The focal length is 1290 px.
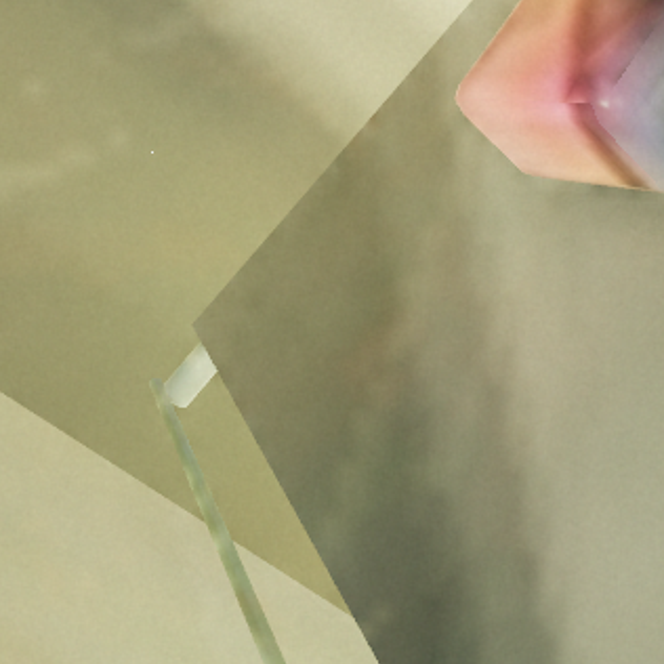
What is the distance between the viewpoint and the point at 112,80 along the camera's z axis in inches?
8.66

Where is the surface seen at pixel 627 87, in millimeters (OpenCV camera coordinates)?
(30, -25, 126)

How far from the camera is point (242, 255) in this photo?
0.237m

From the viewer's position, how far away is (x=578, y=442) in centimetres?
13.4

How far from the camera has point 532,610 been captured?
125 millimetres

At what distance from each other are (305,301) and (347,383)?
0.097ft

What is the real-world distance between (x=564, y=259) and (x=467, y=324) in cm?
1.6

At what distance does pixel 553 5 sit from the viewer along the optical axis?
0.479 feet

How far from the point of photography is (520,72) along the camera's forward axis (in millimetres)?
142

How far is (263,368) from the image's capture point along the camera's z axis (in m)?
0.203

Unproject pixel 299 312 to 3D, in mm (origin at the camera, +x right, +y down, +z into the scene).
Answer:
(-5, -3, 205)

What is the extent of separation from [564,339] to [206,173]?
101 millimetres

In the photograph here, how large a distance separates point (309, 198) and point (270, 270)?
0.052 feet

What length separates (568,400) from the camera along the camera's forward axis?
0.140m

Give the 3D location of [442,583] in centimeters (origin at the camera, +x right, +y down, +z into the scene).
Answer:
(1.2, 2.6, 13.8)

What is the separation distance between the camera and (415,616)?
138mm

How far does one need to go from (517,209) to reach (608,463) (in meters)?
0.053
